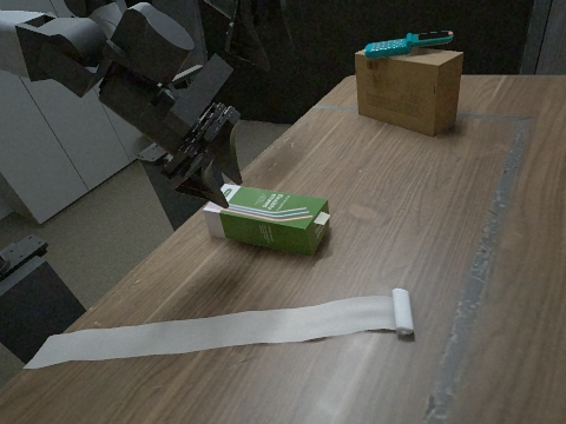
Along the viewing direction, how far away is the teal flip phone seen at (377, 53) in cm? Roughly is fine. 72 cm
Is it the case that the green package seen at (294, 227) is closer to the camera than the brown cardboard box seen at (394, 94)? Yes
how far is it the green package seen at (294, 227) to the teal flip phone seen at (377, 53)
I need it in cm. Roughly is fine. 43 cm
At what distance from the camera does the surface at (329, 356) appear in cm? Roughly is fine. 42 cm
